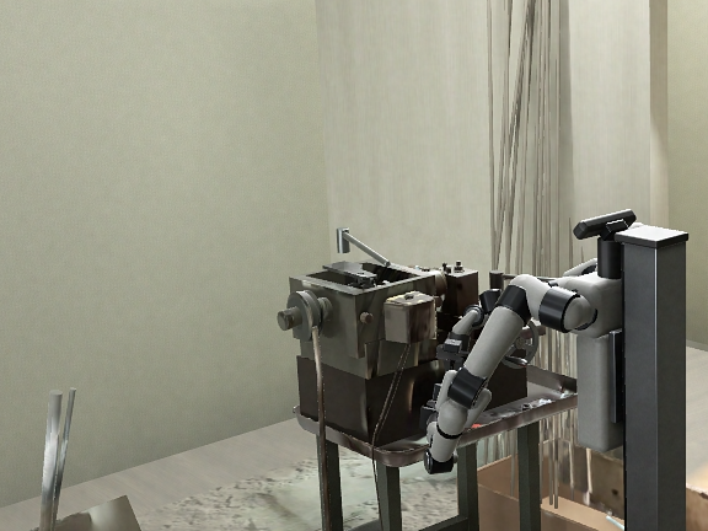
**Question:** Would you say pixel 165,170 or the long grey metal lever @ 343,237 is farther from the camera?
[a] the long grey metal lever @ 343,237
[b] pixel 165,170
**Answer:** b

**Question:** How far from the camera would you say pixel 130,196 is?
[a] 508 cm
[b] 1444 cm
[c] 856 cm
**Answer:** a

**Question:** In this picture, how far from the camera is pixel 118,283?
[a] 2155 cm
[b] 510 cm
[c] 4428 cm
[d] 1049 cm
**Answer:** b

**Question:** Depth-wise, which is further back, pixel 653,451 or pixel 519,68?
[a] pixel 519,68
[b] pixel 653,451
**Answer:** a

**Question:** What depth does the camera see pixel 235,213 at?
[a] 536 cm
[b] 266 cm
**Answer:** a

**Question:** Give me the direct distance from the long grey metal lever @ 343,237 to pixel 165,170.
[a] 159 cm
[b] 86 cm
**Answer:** a

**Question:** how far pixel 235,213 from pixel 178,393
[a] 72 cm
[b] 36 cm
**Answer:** a

